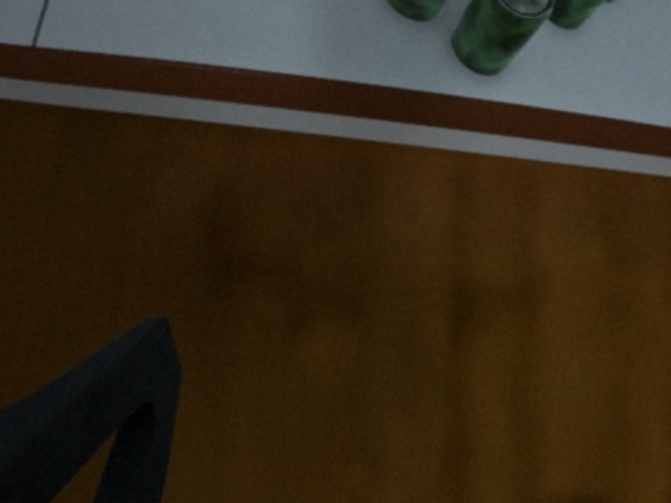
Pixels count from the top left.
Which of these two is further from the camera: the point at [29, 449], the point at [143, 425]?
Answer: The point at [143, 425].
the depth at the point at [53, 432]? Roughly is fine. Say it as you would aloud.
Answer: Three inches.
Estimate depth: the point at [24, 449]. Roughly is fine. Say it as you would aloud.
Answer: Three inches.
